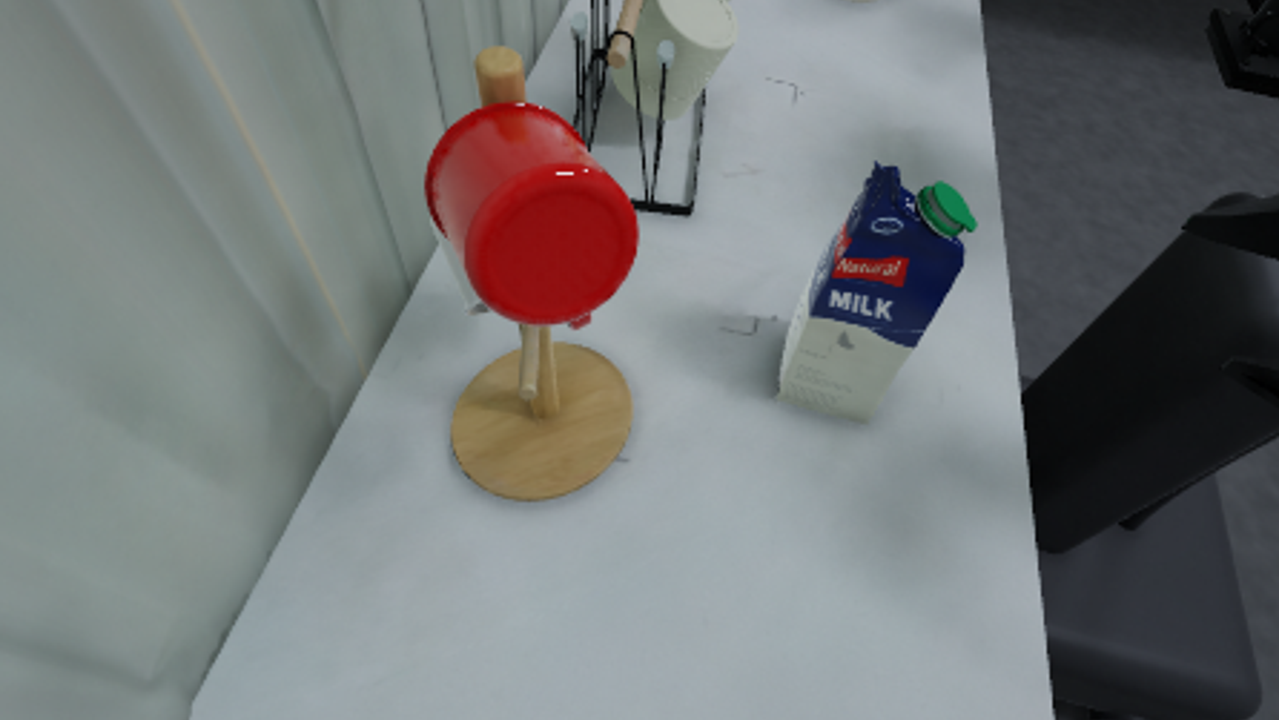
What's the end-to-end length of the red mug @ (531, 248), in centimeters? Number only.
=> 9.5
Judging by the image, how wide do you think the wooden mug tree @ (537, 405) is, in centimeters? Number only.
=> 12.7
is the red mug @ (531, 248) thinner than 10 centimetres across
True or false?
=> True
